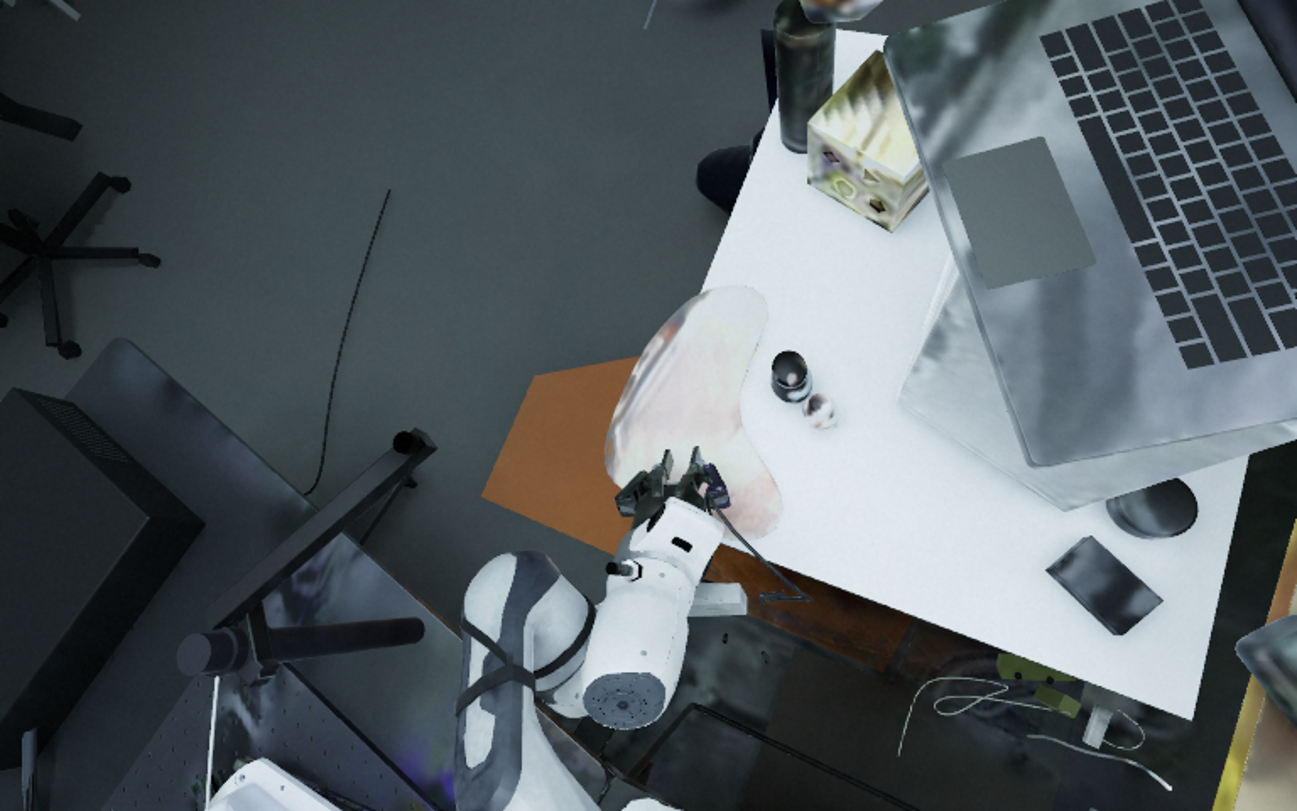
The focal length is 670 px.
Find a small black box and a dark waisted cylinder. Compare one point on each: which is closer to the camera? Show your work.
Small black box: at (1128, 592), depth ≈ 74.9 cm
Dark waisted cylinder: at (792, 375), depth ≈ 85.3 cm
Depths: 74.9 < 85.3
Answer: small black box
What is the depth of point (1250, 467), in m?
1.343
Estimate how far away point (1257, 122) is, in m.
0.470
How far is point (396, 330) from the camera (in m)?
1.878
